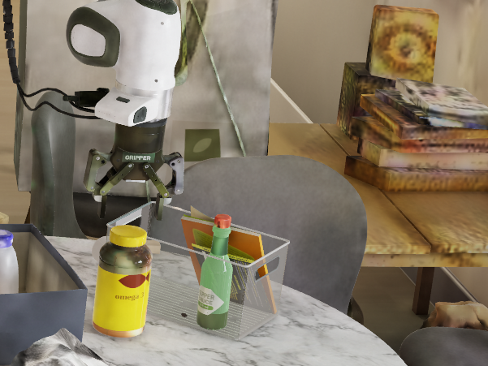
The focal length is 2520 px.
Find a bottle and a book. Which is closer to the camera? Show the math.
Bottle: pixel (126, 290), depth ≈ 380.0 cm
Book: pixel (422, 118), depth ≈ 539.6 cm
Depths: 380.0 < 539.6
Answer: bottle
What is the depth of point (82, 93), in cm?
379.3
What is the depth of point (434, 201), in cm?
540.8
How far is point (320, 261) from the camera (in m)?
4.576
